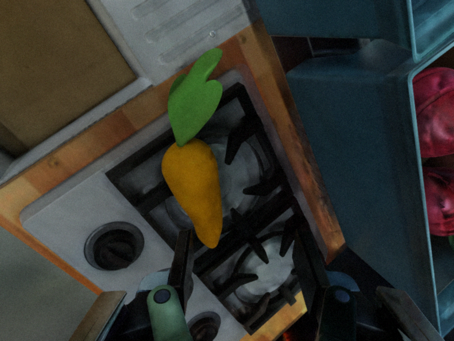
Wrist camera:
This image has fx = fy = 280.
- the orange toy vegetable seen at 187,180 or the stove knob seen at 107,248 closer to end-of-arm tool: the orange toy vegetable
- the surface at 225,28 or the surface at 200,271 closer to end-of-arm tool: the surface at 200,271
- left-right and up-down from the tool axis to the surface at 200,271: left: 0.04 meters; down: 0.12 meters
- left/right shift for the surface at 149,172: left: 0.08 meters
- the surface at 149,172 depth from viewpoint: 0.24 meters
